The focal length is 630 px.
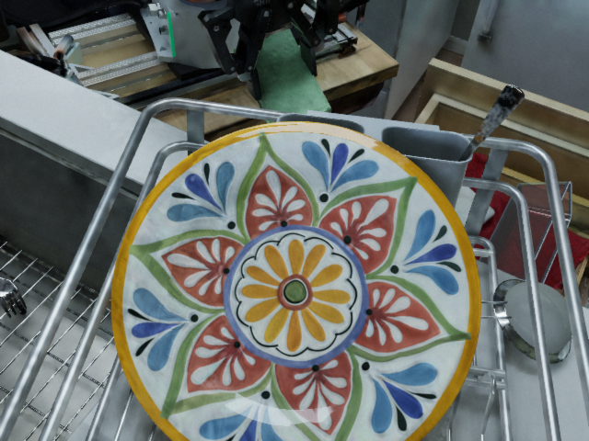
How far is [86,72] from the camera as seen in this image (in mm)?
1006

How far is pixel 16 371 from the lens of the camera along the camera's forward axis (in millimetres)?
755

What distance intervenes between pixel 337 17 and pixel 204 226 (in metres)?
0.282

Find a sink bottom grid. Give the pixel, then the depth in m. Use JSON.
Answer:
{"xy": [3, 240], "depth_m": 0.851}

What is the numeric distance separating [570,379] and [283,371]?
0.248m

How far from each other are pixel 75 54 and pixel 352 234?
77.0 cm

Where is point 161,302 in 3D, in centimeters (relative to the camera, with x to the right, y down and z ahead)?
(-9.6, 5.9, 45.2)

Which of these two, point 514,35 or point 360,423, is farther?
point 514,35

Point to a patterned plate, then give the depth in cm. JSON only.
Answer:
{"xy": [274, 298], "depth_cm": 46.1}

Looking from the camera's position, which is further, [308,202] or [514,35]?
[514,35]

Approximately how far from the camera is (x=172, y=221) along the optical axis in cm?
46.7

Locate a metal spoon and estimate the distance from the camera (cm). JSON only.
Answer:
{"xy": [499, 108], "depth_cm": 45.6}

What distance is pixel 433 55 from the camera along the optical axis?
2.255 meters

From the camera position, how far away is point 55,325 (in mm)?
386

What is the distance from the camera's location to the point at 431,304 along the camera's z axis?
0.451 m

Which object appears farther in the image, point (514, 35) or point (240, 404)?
point (514, 35)

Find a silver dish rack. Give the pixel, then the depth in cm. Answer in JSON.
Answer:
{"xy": [46, 338], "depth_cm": 37.9}

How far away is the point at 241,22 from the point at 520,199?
299mm

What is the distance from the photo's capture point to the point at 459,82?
2.876 feet

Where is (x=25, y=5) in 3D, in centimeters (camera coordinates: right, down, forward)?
(-50.5, -40.3, 117.9)

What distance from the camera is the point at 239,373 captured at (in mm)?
446
